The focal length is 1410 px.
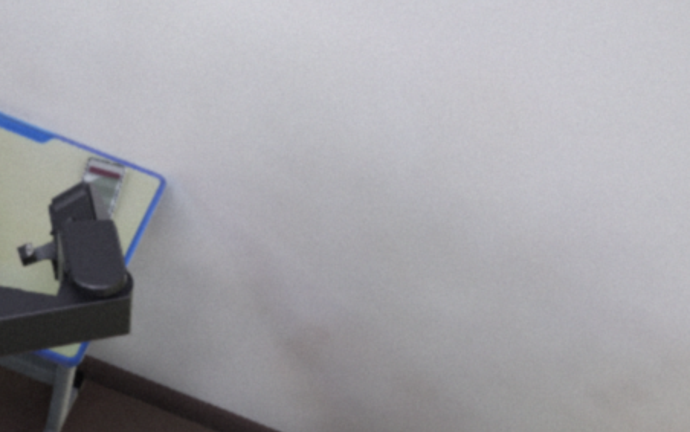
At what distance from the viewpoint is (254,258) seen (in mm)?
2770

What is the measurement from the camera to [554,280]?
2.59 meters

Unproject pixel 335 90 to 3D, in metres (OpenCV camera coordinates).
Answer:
(-0.018, -0.211, 2.394)

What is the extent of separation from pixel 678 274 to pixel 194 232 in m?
0.91

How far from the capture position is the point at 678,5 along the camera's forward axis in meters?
2.10

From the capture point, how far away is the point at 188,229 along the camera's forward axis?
2759 mm

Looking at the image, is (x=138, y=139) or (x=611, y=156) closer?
(x=611, y=156)

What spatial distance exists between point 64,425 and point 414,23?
1.40 metres

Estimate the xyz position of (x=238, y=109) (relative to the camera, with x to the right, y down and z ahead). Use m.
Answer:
(-0.187, -0.188, 2.484)

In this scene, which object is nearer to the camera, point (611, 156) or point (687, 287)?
point (611, 156)

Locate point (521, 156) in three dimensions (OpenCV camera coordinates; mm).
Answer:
(292, -99, 2393)

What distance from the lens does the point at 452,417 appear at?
2.97 m

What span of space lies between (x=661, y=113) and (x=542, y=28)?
9.34 inches

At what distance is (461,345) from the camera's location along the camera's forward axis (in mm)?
2794

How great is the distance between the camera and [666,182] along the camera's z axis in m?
2.35

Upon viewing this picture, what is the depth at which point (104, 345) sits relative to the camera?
3.13m

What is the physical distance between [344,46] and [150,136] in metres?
0.47

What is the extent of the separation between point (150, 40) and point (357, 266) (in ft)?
1.99

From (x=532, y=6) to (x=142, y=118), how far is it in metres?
0.77

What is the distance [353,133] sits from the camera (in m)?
2.46
